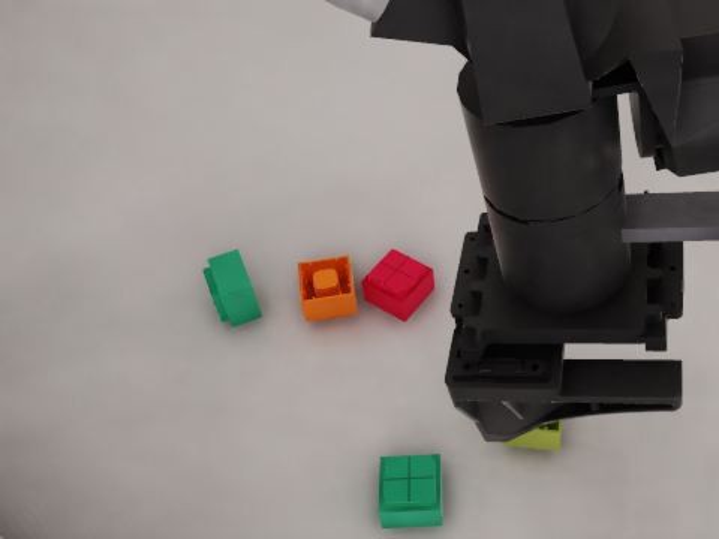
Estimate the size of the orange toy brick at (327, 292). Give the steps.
Actual size ≈ 3.8 cm
Edges: (322, 259), (331, 318)
Apparent size = √((331 - 322)² + (318 - 259)²) = 60 px
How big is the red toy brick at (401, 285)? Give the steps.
Actual size ≈ 3.9 cm
Edges: (371, 269), (425, 299)
Apparent size = √((425 - 371)² + (299 - 269)²) = 62 px
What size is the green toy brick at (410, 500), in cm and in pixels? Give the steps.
Actual size ≈ 3.7 cm
Edges: (409, 455), (411, 526)
Apparent size = √((411 - 409)² + (526 - 455)²) = 71 px
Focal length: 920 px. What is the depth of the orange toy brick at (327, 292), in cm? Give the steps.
Depth = focal length · actual size / apparent size = 920 · 3.8 / 60 = 58.3 cm
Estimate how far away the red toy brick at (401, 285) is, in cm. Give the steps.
Depth = focal length · actual size / apparent size = 920 · 3.9 / 62 = 57.9 cm
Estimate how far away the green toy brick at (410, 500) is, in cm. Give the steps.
Depth = focal length · actual size / apparent size = 920 · 3.7 / 71 = 47.9 cm
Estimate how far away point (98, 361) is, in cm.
55.3
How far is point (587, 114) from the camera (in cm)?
31.6
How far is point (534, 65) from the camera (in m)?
0.279
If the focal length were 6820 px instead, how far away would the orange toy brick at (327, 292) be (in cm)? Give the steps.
Depth = focal length · actual size / apparent size = 6820 · 3.8 / 60 = 431.9 cm
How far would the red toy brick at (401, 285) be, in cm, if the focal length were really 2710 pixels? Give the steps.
Depth = focal length · actual size / apparent size = 2710 · 3.9 / 62 = 170.5 cm
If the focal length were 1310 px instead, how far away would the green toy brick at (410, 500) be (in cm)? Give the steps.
Depth = focal length · actual size / apparent size = 1310 · 3.7 / 71 = 68.3 cm
